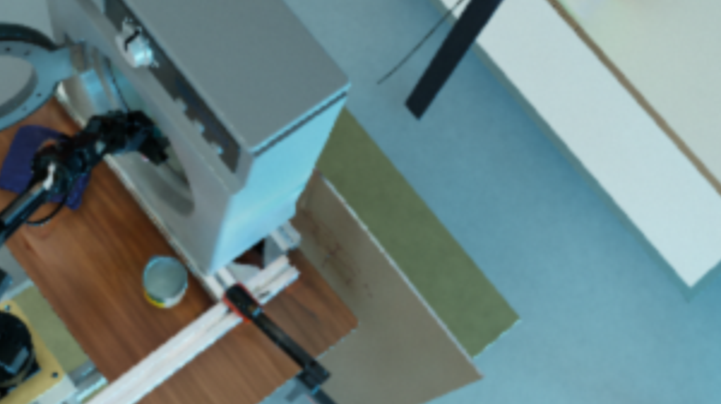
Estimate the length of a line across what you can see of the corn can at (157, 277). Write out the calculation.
True size ≈ 6.7 cm
Edge pixels: (141, 275), (187, 281)
Size in pixels = √((187 − 141)² + (281 − 275)²) = 46 px
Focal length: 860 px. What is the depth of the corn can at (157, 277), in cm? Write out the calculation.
Depth = focal length × true size / size in pixels = 860 × 6.7 / 46 = 125.3 cm
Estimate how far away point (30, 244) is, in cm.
131.5
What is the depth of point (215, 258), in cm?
121.4
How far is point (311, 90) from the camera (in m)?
0.91
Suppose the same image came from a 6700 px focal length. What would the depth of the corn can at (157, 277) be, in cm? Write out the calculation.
Depth = focal length × true size / size in pixels = 6700 × 6.7 / 46 = 975.9 cm
